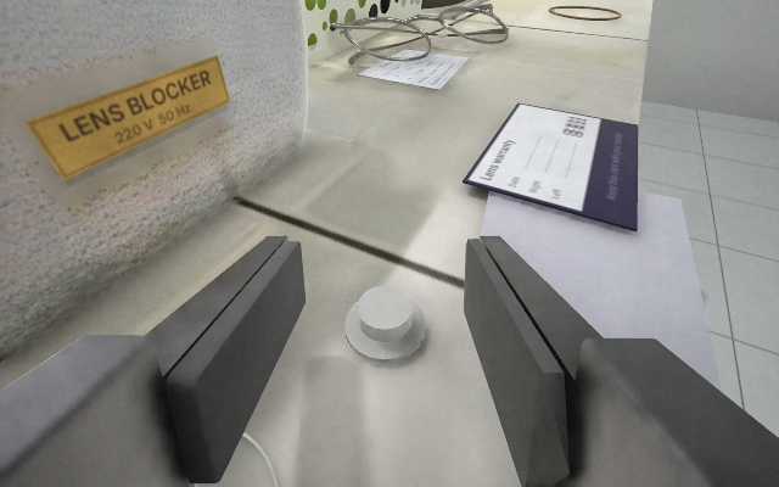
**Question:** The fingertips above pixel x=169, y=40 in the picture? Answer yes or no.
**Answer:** no

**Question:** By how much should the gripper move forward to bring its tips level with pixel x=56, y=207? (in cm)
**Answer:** 0.6cm

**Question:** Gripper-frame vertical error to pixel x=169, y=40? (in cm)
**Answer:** 4.8cm up

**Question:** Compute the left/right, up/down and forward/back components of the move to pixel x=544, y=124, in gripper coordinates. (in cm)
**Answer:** 7.1cm right, then 2.6cm up, then 11.2cm forward

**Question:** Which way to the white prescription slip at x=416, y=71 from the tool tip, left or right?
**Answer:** right

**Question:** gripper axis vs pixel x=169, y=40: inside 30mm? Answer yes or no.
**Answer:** no

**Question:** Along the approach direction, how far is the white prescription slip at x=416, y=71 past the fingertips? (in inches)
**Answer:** 7.4in

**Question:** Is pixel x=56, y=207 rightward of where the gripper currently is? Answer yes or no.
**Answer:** no

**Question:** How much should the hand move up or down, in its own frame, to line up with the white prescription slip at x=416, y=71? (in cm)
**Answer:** 5.5cm up

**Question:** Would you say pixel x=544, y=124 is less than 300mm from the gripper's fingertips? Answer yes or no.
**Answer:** yes

